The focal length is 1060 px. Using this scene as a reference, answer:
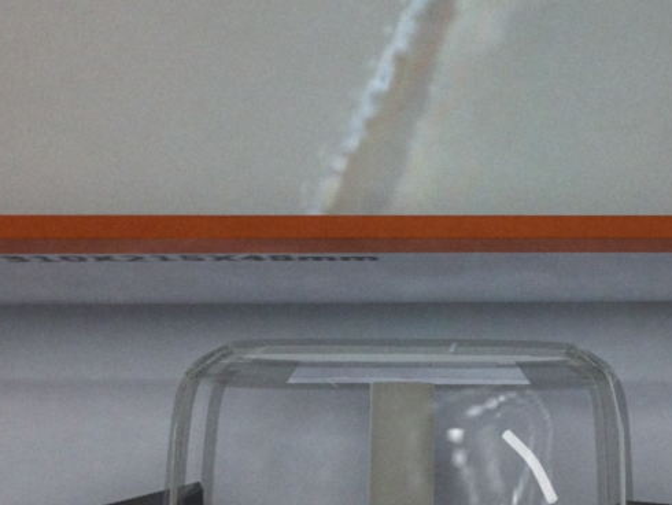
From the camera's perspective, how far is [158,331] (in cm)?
14.5

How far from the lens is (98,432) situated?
14.3cm

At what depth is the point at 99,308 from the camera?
146 mm

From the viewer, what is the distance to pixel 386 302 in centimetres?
14.4

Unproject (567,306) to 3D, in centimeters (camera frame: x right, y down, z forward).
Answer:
(3.1, 0.7, 14.2)

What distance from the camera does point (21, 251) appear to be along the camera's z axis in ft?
0.352

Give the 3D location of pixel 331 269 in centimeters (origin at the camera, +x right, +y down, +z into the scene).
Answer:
(0.0, 0.2, 11.7)

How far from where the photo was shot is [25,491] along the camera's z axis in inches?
5.61

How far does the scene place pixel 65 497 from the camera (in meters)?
0.142

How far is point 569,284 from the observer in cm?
12.7

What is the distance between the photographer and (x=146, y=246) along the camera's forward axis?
0.104 metres
